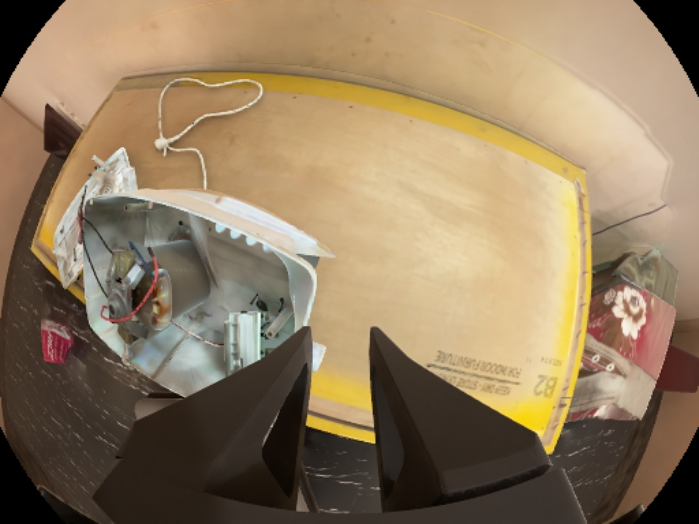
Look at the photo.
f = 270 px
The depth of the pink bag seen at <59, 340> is 641 millimetres.
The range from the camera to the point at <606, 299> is 330 millimetres.
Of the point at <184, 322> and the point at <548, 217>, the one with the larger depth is the point at <548, 217>.
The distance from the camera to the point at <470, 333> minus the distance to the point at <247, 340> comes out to 83 millimetres.
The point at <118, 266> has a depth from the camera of 153 millimetres.
